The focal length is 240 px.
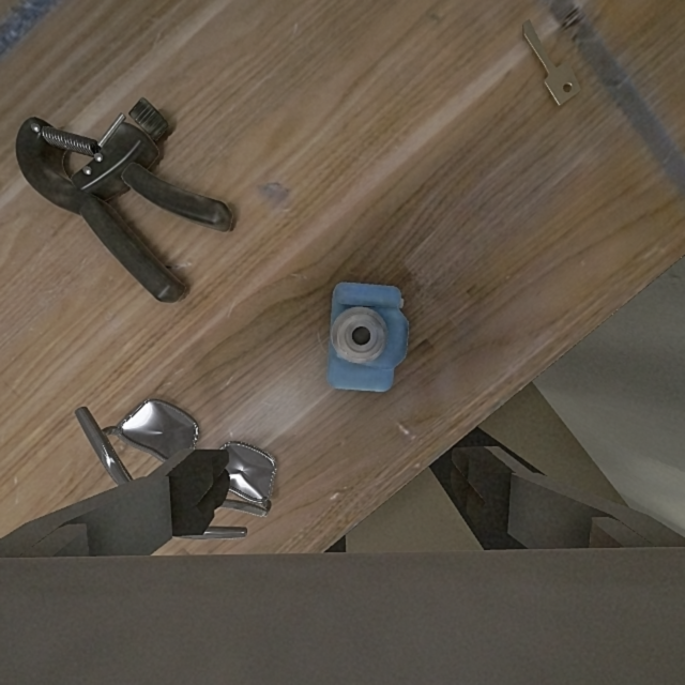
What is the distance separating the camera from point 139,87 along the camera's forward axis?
0.187 metres

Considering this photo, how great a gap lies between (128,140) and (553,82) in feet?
1.073

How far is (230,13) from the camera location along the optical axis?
0.608 feet

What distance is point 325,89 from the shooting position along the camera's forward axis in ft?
0.626

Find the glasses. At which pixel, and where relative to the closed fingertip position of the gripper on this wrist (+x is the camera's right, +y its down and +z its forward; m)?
[165, 428], offset (-0.148, 0.028, 0.115)

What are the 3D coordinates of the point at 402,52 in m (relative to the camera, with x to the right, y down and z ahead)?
(0.048, -0.229, 0.190)

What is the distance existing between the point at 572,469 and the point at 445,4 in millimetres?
1638

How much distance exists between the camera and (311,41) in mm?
188

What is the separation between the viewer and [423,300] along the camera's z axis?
20.4 cm

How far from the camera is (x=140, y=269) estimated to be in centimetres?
17.7

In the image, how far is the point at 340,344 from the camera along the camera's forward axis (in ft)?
0.535

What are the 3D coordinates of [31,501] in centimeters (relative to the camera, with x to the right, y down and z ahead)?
(-26.7, 13.6, 20.7)

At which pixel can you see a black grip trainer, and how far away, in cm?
(34,141), 17.0 cm

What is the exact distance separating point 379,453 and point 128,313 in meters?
0.242

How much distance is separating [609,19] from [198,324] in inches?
16.27

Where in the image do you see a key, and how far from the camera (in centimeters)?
(561, 96), 19.3 centimeters

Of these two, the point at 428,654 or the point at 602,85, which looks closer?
the point at 428,654

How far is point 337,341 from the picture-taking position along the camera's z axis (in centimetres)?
17.0

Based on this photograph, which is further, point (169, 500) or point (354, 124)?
point (354, 124)

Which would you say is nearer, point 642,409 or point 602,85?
point 602,85
